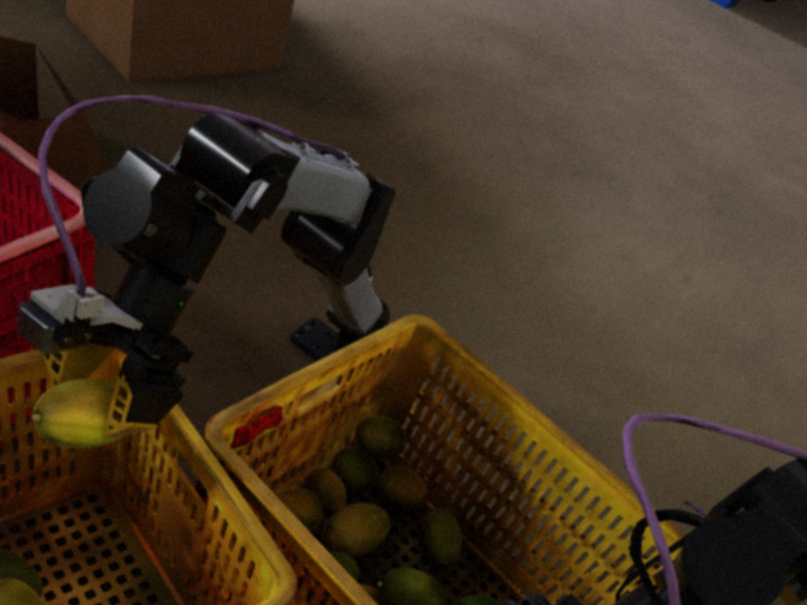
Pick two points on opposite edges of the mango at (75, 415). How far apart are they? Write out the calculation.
Real size ≈ 5.9 cm
Edges: (70, 380), (81, 449)
Size in the image = √((81 - 70)² + (449 - 380)²) = 70 px
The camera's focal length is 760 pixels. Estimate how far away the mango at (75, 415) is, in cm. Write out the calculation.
Depth = focal length · real size / size in the image = 760 · 5.9 / 70 = 64.1 cm
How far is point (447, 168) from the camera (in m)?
1.752
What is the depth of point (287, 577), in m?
0.650
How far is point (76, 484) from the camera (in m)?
0.926
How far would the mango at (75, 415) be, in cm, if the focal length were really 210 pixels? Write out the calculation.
Depth = focal length · real size / size in the image = 210 · 5.9 / 70 = 17.7 cm
